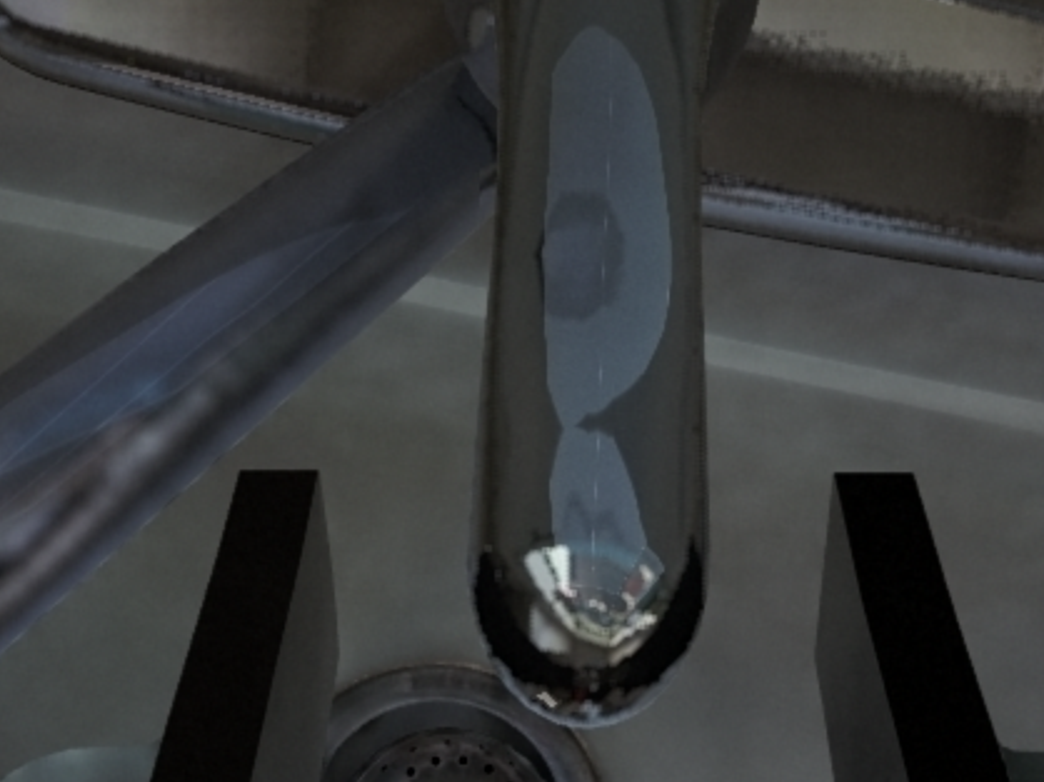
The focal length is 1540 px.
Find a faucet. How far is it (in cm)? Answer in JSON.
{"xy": [358, 201], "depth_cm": 23.0}
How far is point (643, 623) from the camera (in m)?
0.118
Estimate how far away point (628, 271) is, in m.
0.138
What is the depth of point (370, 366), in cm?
49.0
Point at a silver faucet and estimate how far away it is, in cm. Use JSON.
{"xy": [982, 61], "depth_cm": 29.1}
